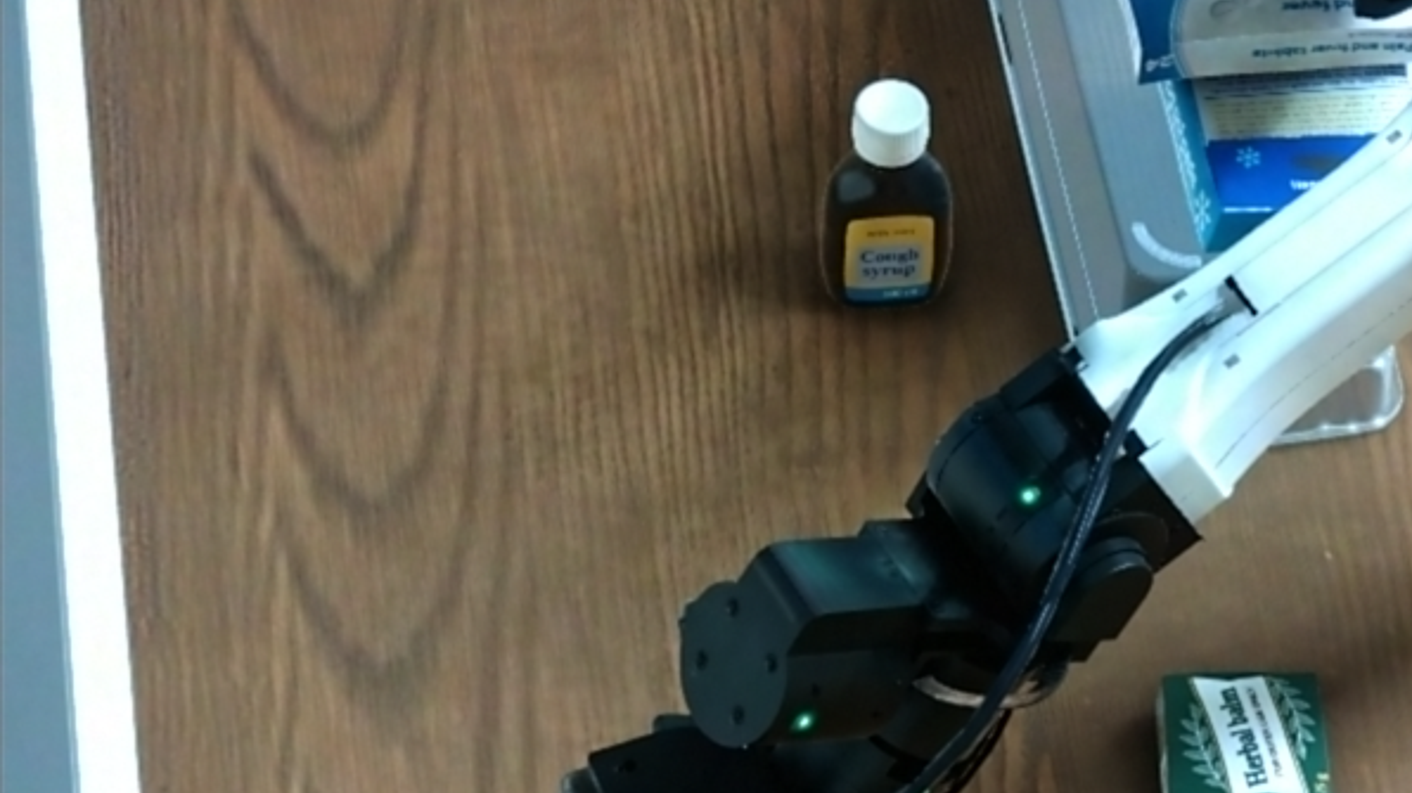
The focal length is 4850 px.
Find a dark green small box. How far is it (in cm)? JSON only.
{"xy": [1263, 739], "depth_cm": 188.1}
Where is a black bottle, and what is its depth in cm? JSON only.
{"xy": [901, 252], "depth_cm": 200.5}
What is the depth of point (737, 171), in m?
2.082
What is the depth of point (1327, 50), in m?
1.945
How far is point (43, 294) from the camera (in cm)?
154.0
